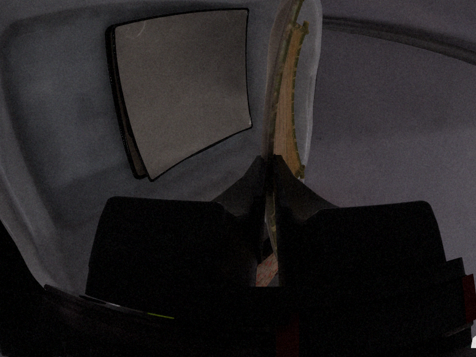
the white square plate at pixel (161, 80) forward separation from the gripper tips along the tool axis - 16.8 centimeters
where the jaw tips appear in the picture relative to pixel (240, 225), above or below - above
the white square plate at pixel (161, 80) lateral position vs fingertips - left by 13.5 centimeters
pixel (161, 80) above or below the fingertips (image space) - above
